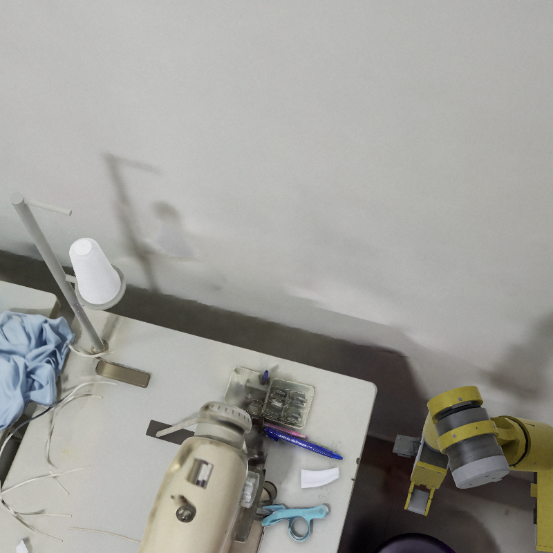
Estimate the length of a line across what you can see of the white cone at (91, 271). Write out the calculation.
True span ≈ 5.2 cm
Endpoints: (76, 275), (111, 266)
Apparent span = √((111 − 76)² + (275 − 266)²) = 36 px
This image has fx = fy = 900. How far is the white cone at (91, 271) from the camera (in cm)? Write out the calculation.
Depth = focal length × true span ÷ apparent span = 900 × 5.2 ÷ 36 = 130.0 cm
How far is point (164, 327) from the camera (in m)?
1.620
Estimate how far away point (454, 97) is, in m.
1.032
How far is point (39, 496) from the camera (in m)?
1.501
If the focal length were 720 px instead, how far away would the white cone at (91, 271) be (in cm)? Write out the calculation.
Depth = focal length × true span ÷ apparent span = 720 × 5.2 ÷ 36 = 104.0 cm
